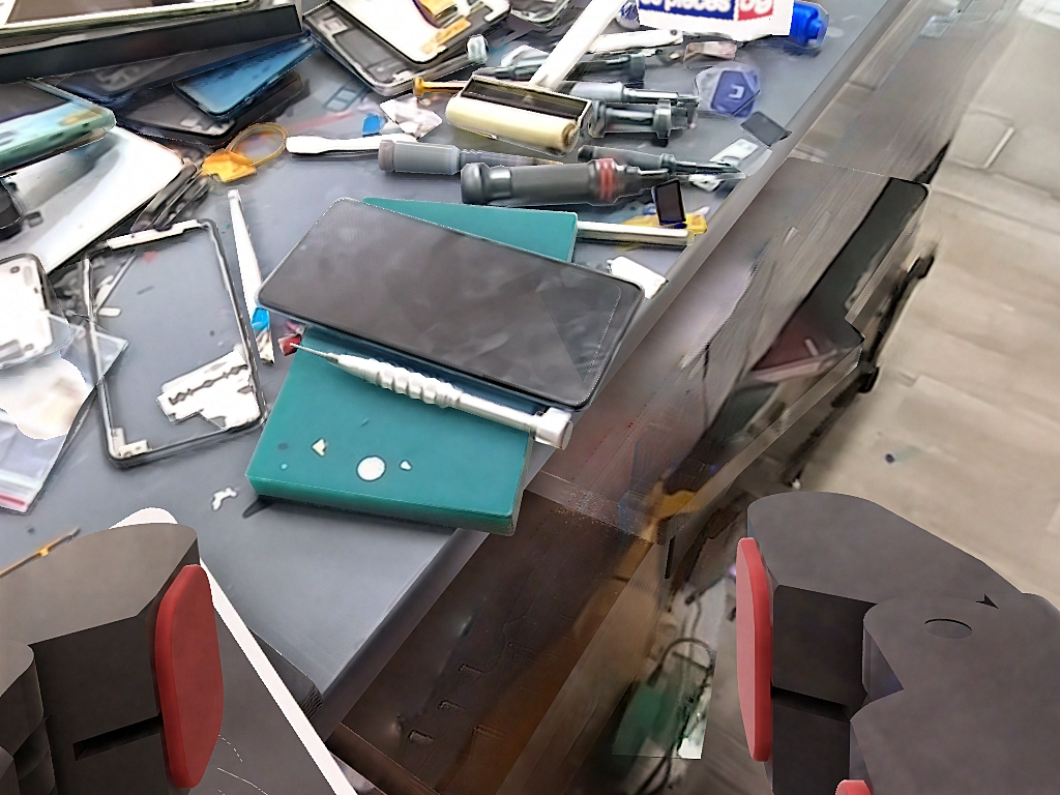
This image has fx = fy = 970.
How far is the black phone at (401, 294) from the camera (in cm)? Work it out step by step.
True size ≈ 15.7 cm
Edge pixels: (283, 259), (614, 357)
Size in pixels = sqrt((614 - 283)^2 + (357 - 259)^2) = 345 px
Depth = focal length * true size / size in pixels = 970 * 15.7 / 345 = 44.1 cm
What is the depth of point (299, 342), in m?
0.432
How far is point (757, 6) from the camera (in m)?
0.544
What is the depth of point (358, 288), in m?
0.425
